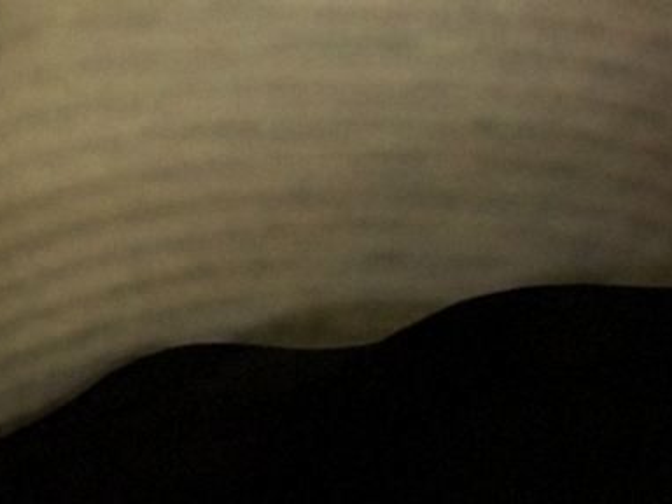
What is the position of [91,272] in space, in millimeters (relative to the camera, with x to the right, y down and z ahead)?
(-72, 6, 813)

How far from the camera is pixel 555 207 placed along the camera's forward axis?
80.1 centimetres

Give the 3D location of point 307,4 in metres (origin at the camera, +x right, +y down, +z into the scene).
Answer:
(-0.008, -0.071, 0.793)

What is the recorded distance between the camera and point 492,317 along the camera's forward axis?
2.220ft

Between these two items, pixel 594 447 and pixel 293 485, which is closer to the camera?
pixel 594 447

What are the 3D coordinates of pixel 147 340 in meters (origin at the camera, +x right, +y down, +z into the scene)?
(-0.056, 0.027, 0.826)

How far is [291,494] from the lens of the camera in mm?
626

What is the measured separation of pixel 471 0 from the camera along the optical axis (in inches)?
30.85

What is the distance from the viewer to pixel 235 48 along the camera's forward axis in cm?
79.8

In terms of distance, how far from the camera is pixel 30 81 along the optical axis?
0.788 metres

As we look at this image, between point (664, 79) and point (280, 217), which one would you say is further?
point (280, 217)

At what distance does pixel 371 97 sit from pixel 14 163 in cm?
10.5

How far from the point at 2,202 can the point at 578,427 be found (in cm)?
24.8

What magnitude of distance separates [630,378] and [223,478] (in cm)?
11.4

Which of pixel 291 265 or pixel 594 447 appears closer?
pixel 594 447

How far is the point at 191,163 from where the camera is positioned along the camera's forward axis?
0.810 meters

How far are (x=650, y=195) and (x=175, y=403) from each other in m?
0.150

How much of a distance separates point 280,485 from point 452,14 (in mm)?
201

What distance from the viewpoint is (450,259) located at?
820mm

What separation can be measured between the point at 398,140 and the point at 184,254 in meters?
0.073

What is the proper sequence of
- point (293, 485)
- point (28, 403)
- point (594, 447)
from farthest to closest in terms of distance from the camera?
point (28, 403)
point (293, 485)
point (594, 447)

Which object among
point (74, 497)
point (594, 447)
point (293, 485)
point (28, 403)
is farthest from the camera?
point (28, 403)

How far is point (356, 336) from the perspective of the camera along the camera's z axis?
0.834 meters
